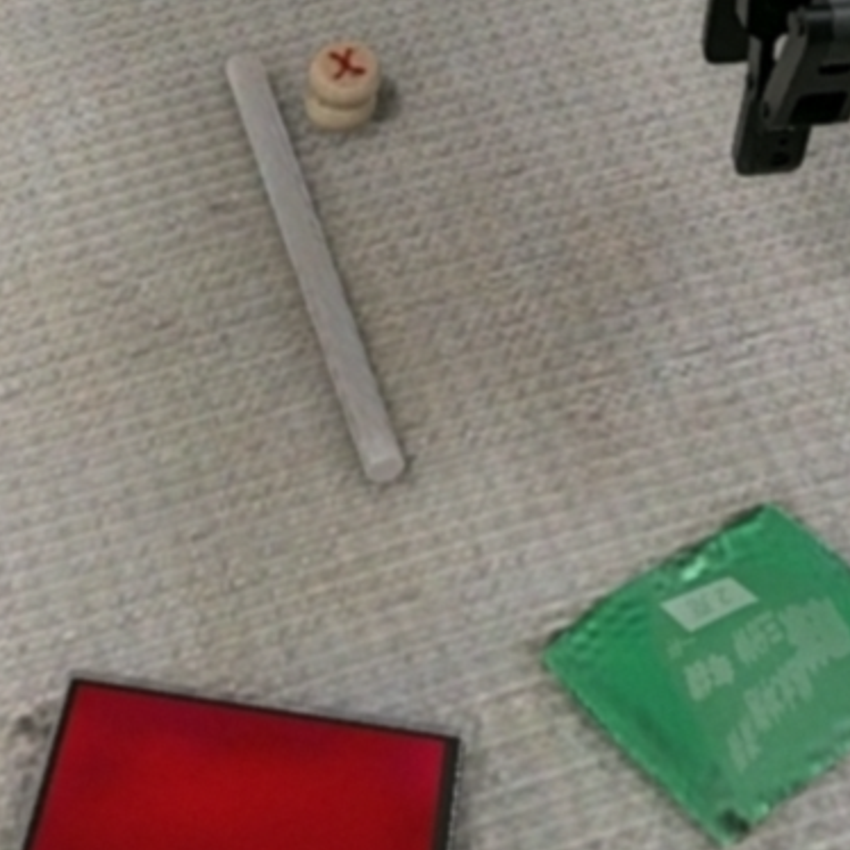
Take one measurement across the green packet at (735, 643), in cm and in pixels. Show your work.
Real span ≈ 8.2 cm
Endpoints: (668, 559), (831, 763)
Apparent span = √((831 − 668)² + (763 − 559)²) = 261 px
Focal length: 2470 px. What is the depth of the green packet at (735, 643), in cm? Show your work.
Depth = focal length × real span ÷ apparent span = 2470 × 8.2 ÷ 261 = 77.6 cm
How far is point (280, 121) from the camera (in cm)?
87.0
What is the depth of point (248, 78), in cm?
87.8
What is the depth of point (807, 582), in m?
0.77
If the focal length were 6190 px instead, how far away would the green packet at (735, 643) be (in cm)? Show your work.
Depth = focal length × real span ÷ apparent span = 6190 × 8.2 ÷ 261 = 194.5 cm
